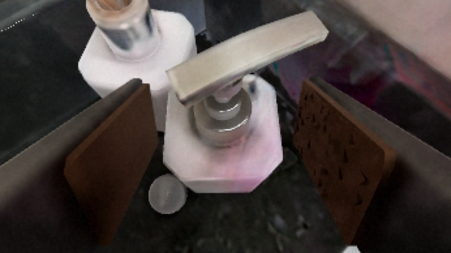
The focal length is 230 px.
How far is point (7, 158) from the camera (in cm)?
18.3
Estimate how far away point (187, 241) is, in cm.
16.2
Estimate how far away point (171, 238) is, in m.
0.163
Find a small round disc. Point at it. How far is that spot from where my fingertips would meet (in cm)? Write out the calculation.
Where the fingertips would meet: pixel (225, 112), depth ≈ 8.8 cm
Small round disc: pixel (168, 197), depth ≈ 16.4 cm
Ahead = object depth - fingertip depth = 16.4 - 8.8 = 7.6 cm
Right of the fingertips ≈ -3.9 cm
Down from the fingertips ≈ 5.2 cm
Distance = sqrt(ahead^2 + right^2 + down^2) = sqrt(7.6^2 + (-3.9)^2 + 5.2^2) = 10.0 cm
